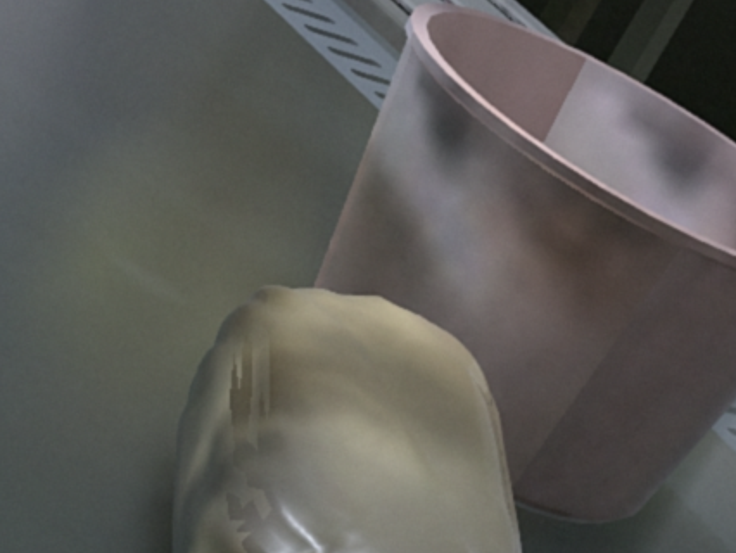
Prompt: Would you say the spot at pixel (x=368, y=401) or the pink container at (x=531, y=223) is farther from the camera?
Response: the pink container at (x=531, y=223)

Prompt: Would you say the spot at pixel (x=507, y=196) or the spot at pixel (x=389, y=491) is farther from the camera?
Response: the spot at pixel (x=507, y=196)

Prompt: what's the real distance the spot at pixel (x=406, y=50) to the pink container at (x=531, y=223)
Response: 48 mm

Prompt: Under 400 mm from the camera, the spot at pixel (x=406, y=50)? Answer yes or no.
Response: no

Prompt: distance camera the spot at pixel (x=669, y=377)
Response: 644 mm

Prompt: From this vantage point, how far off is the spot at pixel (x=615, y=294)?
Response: 632 mm

